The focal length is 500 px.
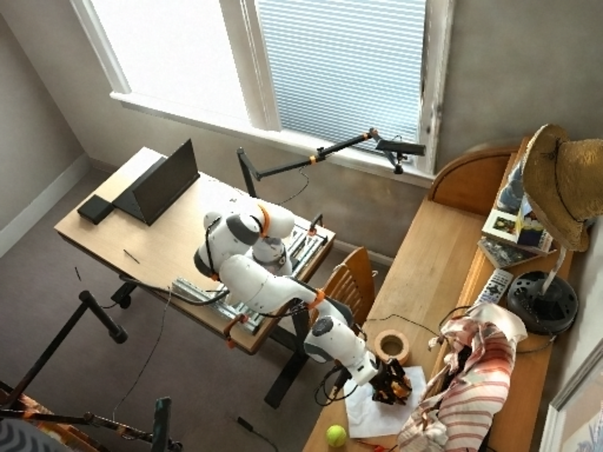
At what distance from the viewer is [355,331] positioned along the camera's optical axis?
7.113ft

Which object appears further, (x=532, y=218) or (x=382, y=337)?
(x=382, y=337)

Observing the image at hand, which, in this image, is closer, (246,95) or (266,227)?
(266,227)

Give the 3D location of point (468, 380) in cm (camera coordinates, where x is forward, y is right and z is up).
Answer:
(115.3, 38.3, -35.6)

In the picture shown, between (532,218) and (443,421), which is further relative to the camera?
(532,218)

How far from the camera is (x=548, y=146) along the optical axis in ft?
3.786

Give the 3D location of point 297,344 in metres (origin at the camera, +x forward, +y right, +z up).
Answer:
(2.490, -0.020, -0.588)

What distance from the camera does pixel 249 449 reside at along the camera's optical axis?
91.07 inches

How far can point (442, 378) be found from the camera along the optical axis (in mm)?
1256

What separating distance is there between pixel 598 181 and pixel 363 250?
40.94 inches

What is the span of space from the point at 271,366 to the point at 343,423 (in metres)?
0.975

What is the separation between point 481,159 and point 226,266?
1.093 metres

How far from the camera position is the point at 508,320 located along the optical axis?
1214mm

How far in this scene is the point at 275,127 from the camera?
243.6 centimetres

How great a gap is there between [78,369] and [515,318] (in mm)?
2305

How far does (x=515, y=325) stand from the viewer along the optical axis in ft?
3.999

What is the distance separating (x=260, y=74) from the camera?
7.267 feet
